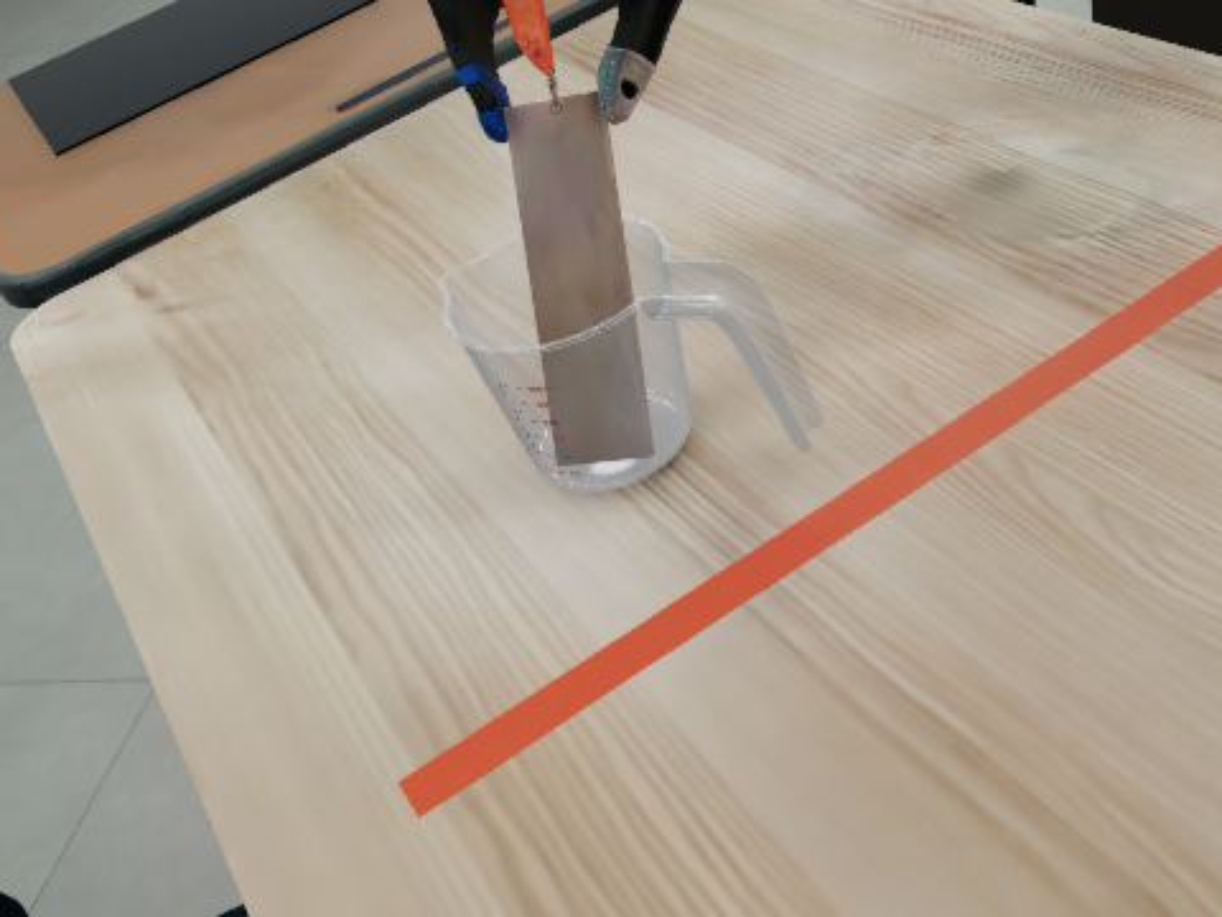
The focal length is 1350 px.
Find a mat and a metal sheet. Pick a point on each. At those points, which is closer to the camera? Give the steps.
Mat: at (128, 70), depth ≈ 113.3 cm
Metal sheet: at (599, 281), depth ≈ 55.6 cm
Comparison: 55.6 < 113.3
Closer to the camera: metal sheet
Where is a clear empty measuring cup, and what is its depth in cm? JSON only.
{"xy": [602, 403], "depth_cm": 52.5}
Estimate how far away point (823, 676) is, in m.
0.46
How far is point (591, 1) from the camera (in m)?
0.98
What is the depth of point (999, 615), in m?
0.46
